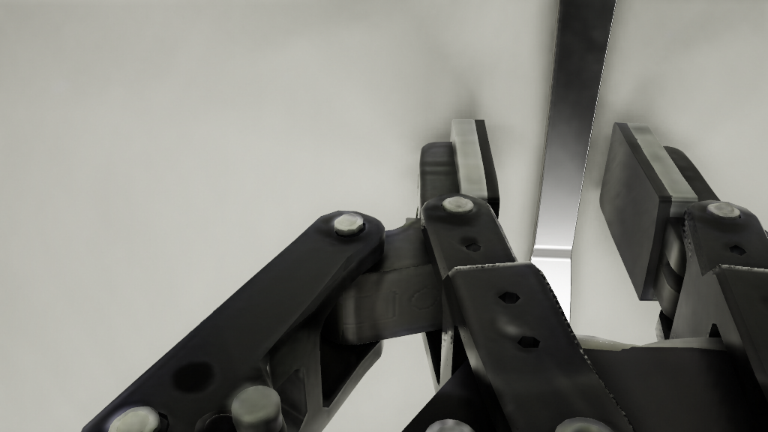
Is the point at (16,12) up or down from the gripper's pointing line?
up
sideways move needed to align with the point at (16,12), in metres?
0.115 metres to the left
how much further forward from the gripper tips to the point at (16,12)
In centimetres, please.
0.5 centimetres
